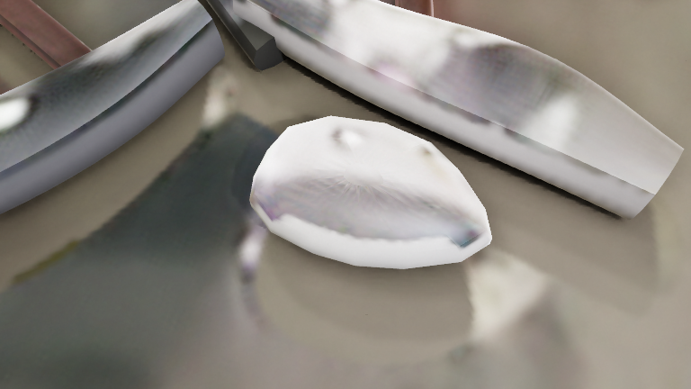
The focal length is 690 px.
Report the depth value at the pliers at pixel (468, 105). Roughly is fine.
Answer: Roughly 7 in from the viewpoint.
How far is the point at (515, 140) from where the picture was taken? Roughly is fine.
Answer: Approximately 7 in.
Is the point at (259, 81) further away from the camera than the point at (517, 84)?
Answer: yes
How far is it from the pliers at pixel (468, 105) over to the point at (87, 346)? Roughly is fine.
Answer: Roughly 5 in.
